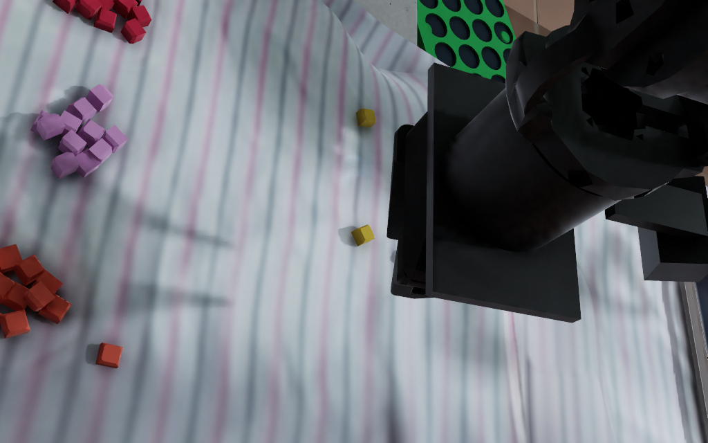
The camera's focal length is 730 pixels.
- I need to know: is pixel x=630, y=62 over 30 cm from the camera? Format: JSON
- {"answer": false}
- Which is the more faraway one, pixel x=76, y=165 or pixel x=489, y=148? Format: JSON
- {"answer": "pixel x=76, y=165"}
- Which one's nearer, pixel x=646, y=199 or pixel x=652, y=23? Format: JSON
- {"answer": "pixel x=652, y=23"}
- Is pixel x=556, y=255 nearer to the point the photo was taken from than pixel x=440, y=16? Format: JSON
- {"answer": true}
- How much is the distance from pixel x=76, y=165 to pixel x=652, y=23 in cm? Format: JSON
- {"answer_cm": 27.9}
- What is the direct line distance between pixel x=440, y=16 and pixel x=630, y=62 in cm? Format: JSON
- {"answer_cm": 94.8}
